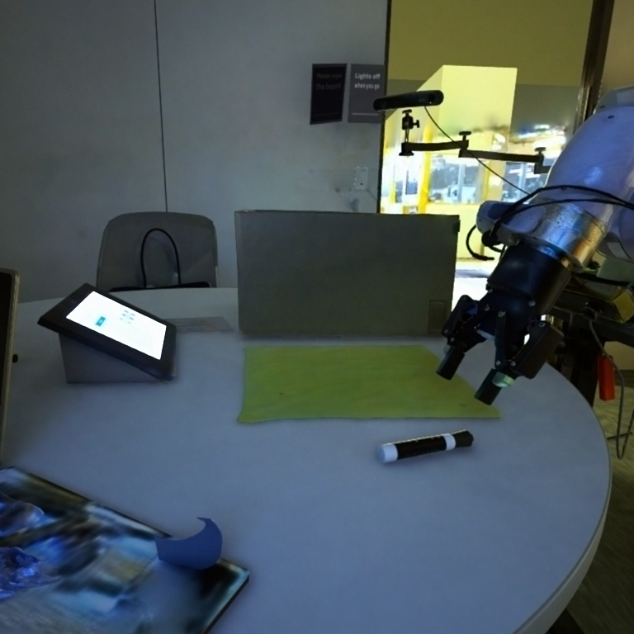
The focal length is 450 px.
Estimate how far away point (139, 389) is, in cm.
67.3
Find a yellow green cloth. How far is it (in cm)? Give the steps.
Location: (397, 378)
Endpoints: (244, 384), (462, 379)
Apparent span = √((462 − 244)² + (384 − 379)²) = 218 px
Actual span ≈ 35.3 cm
Depth = focal length × actual span / apparent span = 450 × 35.3 / 218 = 72.9 cm
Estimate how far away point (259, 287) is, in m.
0.918
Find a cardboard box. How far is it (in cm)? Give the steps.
Location: (360, 260)
Endpoints: (237, 272), (454, 275)
Apparent span = √((454 − 237)² + (275 − 272)²) = 217 px
Actual span ≈ 45.4 cm
Depth = focal length × actual span / apparent span = 450 × 45.4 / 217 = 94.1 cm
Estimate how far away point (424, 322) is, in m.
0.961
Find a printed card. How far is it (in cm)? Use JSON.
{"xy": [184, 324], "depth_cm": 102.4}
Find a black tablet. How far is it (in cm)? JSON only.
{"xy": [139, 342], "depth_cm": 75.5}
